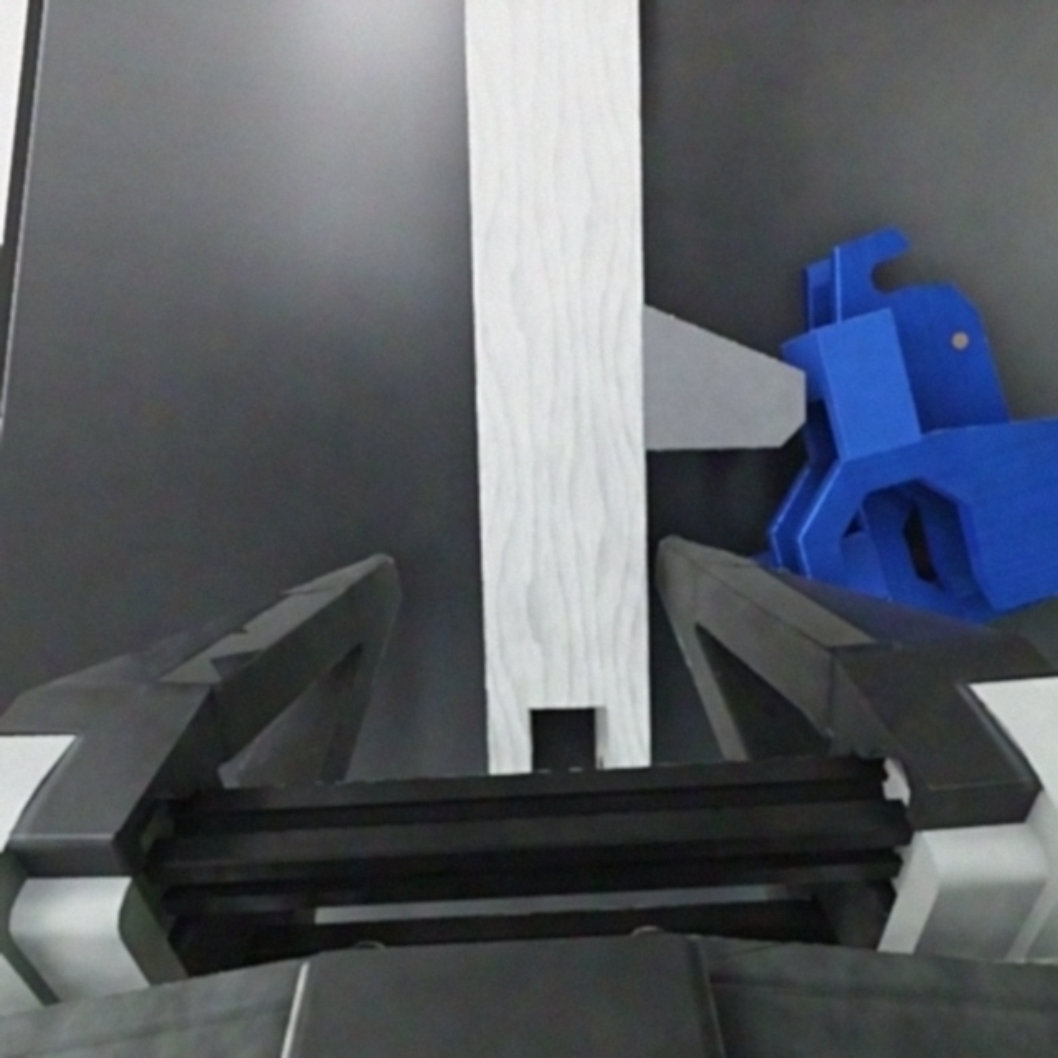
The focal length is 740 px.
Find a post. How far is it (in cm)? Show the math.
Position in the image: (544, 359)
Endpoints: (477, 387), (805, 377)
Size in pixels = √((805 - 477)² + (387 - 377)²) = 328 px
Actual size ≈ 6.7 cm
Depth = focal length · actual size / size in pixels = 740 · 6.7 / 328 = 15.1 cm
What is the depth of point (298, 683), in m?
0.112
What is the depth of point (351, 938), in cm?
10.2
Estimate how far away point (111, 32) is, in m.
0.174
